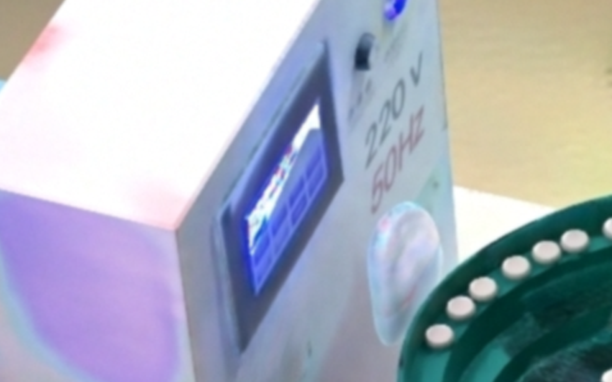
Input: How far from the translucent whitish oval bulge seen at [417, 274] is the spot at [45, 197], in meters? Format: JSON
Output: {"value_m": 0.27}
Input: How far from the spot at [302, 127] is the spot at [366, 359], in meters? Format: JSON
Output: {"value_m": 0.24}
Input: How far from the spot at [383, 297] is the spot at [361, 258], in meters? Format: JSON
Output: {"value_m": 0.09}
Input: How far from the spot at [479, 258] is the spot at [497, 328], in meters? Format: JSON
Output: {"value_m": 0.04}
